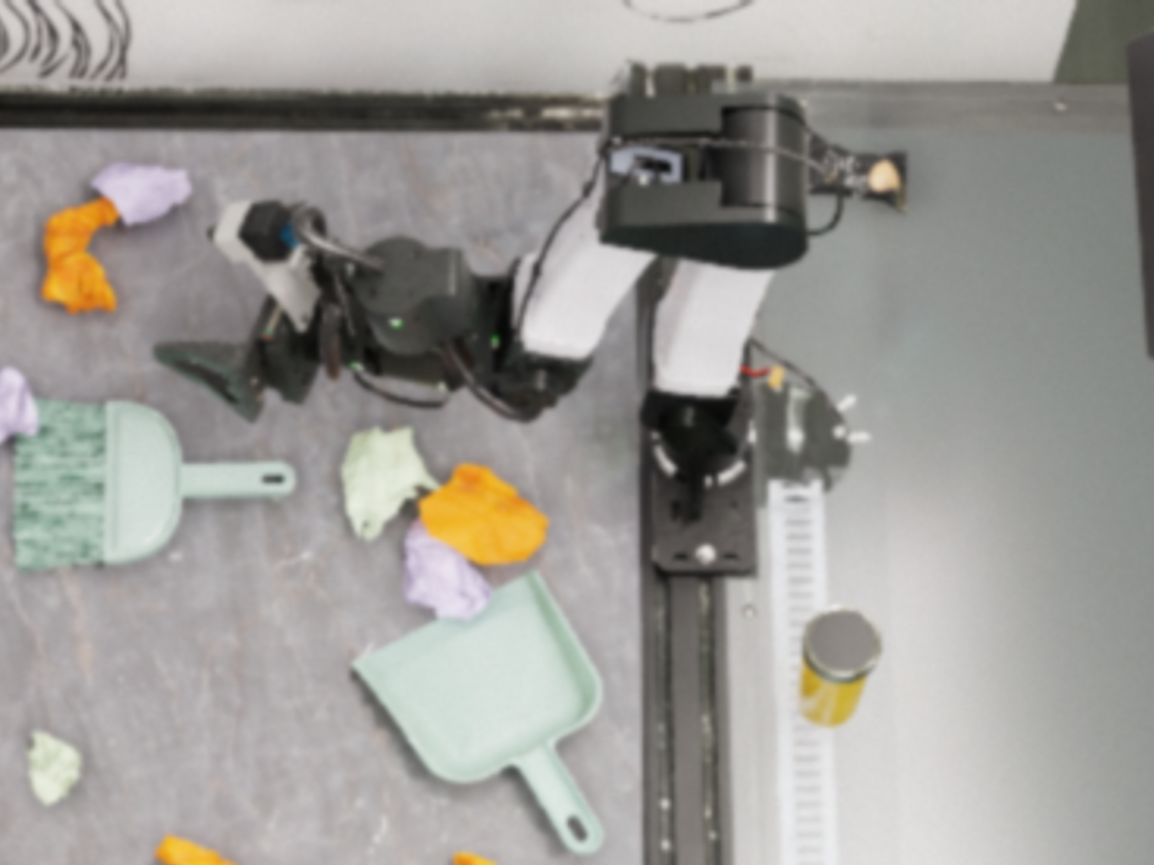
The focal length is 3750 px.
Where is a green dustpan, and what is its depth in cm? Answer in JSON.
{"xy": [484, 709], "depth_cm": 255.3}
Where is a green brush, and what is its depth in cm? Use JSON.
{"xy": [152, 468], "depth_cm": 260.9}
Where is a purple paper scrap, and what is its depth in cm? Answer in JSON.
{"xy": [152, 183], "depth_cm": 268.9}
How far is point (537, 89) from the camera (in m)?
2.793
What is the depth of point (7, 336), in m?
2.659
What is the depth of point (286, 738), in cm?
254.4
